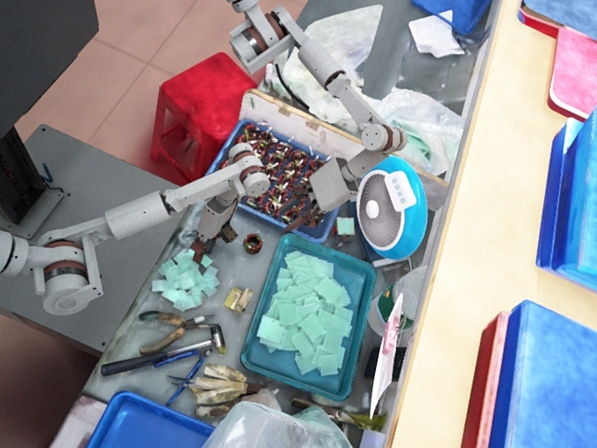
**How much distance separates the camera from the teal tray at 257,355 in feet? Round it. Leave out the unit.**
3

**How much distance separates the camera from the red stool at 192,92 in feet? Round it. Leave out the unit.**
5

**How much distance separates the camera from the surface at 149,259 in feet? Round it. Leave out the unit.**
5

